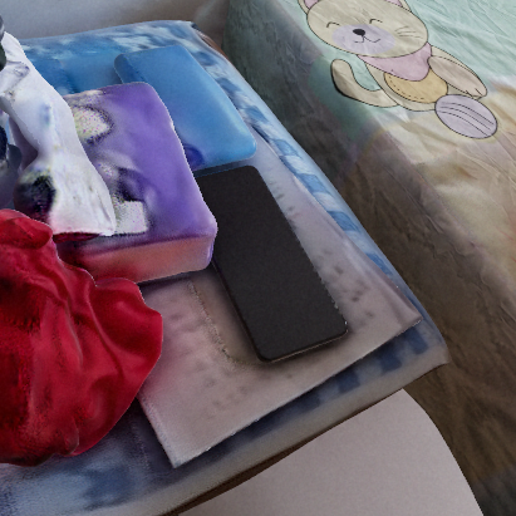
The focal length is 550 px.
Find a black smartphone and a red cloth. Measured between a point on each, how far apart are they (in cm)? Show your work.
Black smartphone: pixel (269, 311), depth ≈ 35.5 cm
Red cloth: pixel (54, 362), depth ≈ 26.3 cm
Offset in the image plane ≈ 11.3 cm
Depth offset = 35.5 - 26.3 = 9.2 cm
Total distance = √(offset in the image plane² + depth offset²) = √(11.3² + 9.2²) = 14.6 cm
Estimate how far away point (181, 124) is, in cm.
42.6
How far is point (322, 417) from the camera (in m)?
0.336
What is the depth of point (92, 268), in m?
0.318
